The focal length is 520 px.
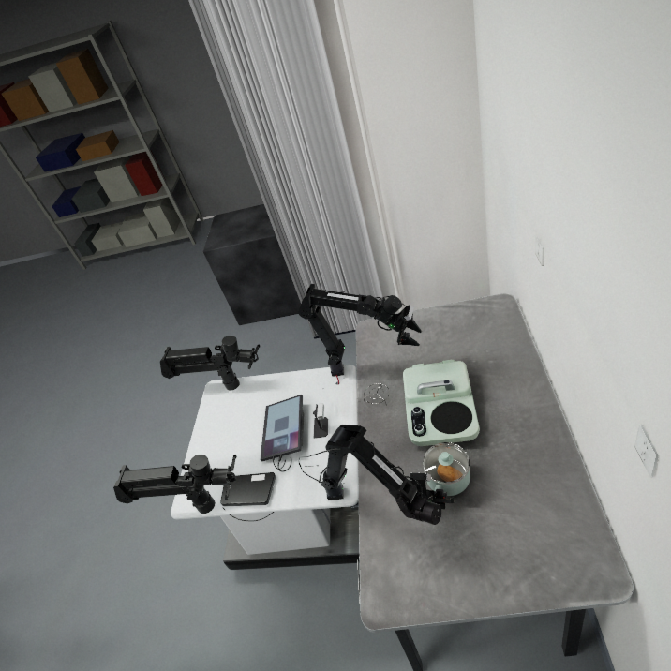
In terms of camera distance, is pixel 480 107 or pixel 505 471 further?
pixel 480 107

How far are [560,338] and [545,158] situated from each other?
23.85 inches

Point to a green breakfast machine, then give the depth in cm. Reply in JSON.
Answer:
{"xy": [429, 390], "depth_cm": 203.9}

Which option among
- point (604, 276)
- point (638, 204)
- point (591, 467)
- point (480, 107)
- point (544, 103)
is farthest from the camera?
point (480, 107)

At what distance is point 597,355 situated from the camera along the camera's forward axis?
1447mm

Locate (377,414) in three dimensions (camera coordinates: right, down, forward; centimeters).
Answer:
(17.0, 32.3, 213.1)

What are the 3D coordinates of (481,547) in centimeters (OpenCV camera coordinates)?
(45.9, 66.9, 164.5)

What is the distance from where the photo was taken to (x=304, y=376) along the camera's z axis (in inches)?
93.44

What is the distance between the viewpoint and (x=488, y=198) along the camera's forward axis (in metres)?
2.742

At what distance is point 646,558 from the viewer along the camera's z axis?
134.9 centimetres

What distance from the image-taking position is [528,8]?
1510 mm

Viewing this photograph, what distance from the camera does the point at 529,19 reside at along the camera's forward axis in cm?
151.9

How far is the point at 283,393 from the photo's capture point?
2322 millimetres

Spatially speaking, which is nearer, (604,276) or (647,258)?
(647,258)

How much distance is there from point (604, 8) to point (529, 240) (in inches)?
40.64

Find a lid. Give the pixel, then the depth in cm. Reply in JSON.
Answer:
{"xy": [443, 463], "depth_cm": 175.5}

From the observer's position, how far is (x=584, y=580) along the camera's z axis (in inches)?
59.29

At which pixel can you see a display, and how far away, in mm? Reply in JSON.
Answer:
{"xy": [283, 416], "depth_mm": 2170}

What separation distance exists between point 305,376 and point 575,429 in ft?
3.718

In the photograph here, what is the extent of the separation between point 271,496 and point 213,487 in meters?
0.246
